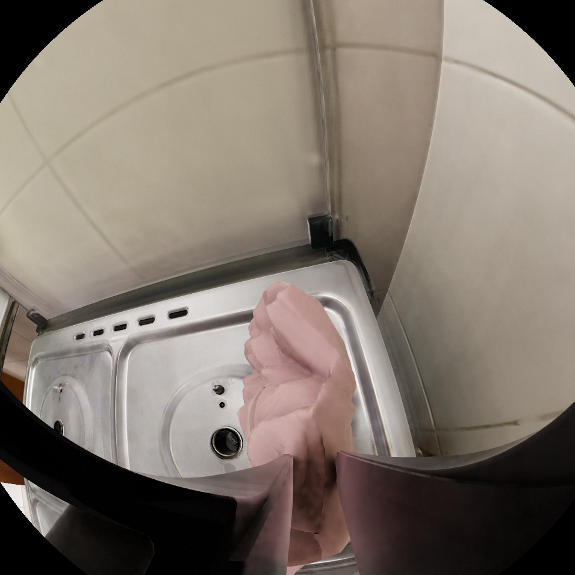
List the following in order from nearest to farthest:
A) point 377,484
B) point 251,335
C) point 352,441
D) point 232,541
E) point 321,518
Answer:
point 232,541
point 377,484
point 321,518
point 352,441
point 251,335

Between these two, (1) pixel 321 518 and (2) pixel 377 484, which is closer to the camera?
(2) pixel 377 484

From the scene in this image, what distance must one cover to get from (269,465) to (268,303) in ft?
0.308

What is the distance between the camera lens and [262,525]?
13 mm

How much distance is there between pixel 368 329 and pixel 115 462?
268mm

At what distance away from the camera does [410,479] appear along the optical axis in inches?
1.01

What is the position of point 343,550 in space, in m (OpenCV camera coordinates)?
(0.040, 0.193, 0.096)

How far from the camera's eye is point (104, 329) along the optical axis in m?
0.225

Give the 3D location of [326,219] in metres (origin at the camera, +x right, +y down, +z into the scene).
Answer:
(0.036, -0.064, 0.219)

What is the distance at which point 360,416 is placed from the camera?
0.516 feet

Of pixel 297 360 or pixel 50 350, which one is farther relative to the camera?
pixel 50 350

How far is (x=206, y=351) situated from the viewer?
20.5cm

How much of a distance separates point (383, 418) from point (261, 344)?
0.105 metres

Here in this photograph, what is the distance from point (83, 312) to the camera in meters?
0.255

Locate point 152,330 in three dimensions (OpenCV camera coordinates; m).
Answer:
(-0.137, 0.043, 0.214)

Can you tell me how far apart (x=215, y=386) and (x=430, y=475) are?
6.92 inches

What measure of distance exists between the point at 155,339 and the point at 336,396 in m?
0.198

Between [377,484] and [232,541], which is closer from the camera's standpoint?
[232,541]

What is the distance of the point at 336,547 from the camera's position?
5.3cm

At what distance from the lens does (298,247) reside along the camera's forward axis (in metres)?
0.252

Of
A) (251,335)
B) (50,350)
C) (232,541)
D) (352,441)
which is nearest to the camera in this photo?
(232,541)

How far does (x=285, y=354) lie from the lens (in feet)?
0.397

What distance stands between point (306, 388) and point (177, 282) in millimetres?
210
